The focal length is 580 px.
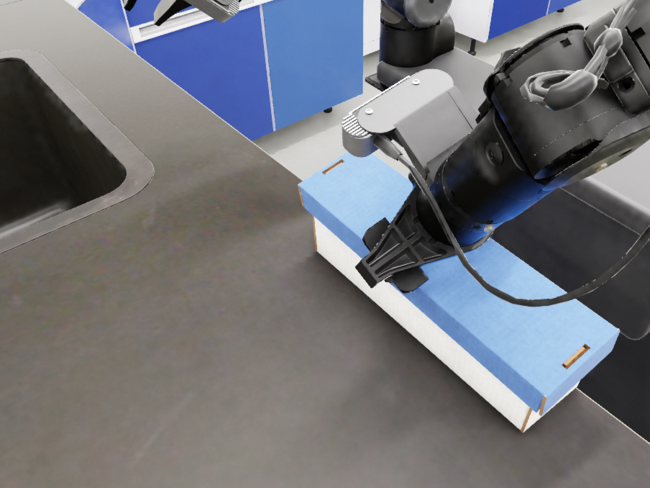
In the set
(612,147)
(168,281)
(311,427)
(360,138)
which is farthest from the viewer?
(168,281)

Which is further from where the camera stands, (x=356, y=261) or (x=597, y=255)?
(x=597, y=255)

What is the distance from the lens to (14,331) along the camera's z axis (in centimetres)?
54.4

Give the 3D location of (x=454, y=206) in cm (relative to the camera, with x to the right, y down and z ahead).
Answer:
(8.4, -2.4, 37.7)

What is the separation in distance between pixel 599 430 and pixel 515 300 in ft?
0.652

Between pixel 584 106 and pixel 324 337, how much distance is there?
1.061 feet

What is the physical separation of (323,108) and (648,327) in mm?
1875

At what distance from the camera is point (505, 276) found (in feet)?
1.501

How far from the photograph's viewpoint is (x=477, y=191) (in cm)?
33.9

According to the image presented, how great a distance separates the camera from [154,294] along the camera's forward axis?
574mm

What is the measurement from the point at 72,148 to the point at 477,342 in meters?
0.806

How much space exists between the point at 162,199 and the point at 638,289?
534 millimetres

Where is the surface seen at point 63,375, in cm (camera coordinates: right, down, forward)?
(-22.8, 11.4, 50.5)

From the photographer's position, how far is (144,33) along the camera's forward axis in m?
1.754

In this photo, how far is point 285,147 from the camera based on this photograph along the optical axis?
238.4 centimetres

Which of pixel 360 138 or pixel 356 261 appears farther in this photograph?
pixel 356 261

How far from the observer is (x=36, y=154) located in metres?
1.118

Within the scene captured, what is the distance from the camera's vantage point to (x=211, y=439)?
17.86 inches

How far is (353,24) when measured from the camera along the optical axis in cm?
223.5

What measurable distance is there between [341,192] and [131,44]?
4.678 feet

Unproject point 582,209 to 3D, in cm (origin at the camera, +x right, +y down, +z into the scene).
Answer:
(27.4, -3.7, 62.5)

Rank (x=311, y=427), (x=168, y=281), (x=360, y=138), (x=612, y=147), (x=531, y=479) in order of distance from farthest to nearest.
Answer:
(x=168, y=281) > (x=311, y=427) > (x=531, y=479) > (x=360, y=138) > (x=612, y=147)

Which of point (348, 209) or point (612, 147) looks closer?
point (612, 147)
